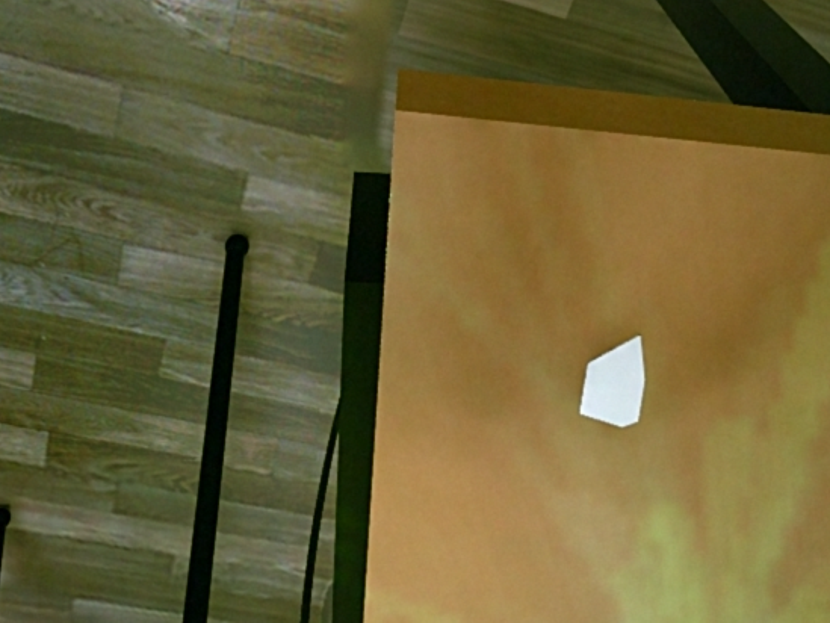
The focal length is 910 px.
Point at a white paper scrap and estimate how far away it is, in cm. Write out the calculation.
Position in the image: (622, 377)
Endpoints: (586, 373), (643, 382)
Apparent span = √((643 − 586)² + (382 − 373)²) = 58 px
True span ≈ 1.2 cm
Distance = focal length × true span / apparent span = 910 × 1.2 / 58 = 18.8 cm
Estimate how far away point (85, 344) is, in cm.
114.6
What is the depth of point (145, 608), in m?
1.412
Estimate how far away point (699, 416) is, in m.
0.194
